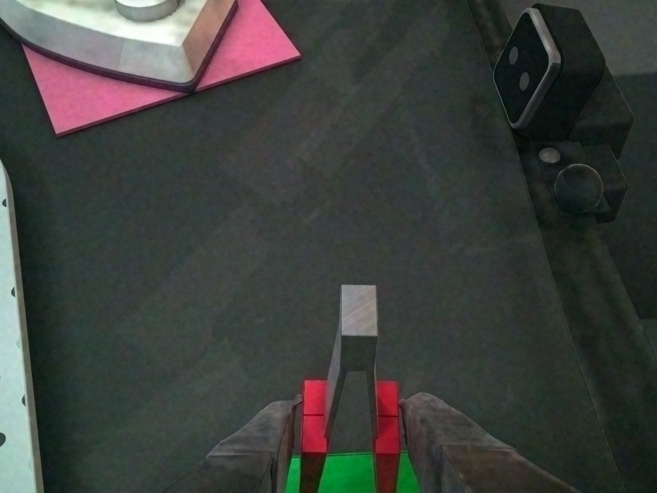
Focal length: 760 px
Along the camera's optical axis, how much farther is the pink rectangular sheet near (66, 84) than the spot at pixel (107, 298)? Tell me briefly. -> Approximately 7.9 centimeters.
What depth does the camera see the spot at pixel (222, 106) at? Tell me briefly. -> Somewhere near 38.2 centimeters.
What is the depth value of the spot at pixel (217, 427)? Tell me briefly. -> About 27.6 centimeters.
Would the spot at pixel (19, 459) be more than 40 centimeters from the camera in this shot? Answer yes or no. -> no
Along the viewing direction, how far away is the spot at pixel (250, 158)? Tell me briefly. -> It's about 35.9 centimeters away.
Which is at less depth: the spot at pixel (50, 75) or the spot at pixel (171, 302)? Tell me briefly. -> Should be the spot at pixel (171, 302).
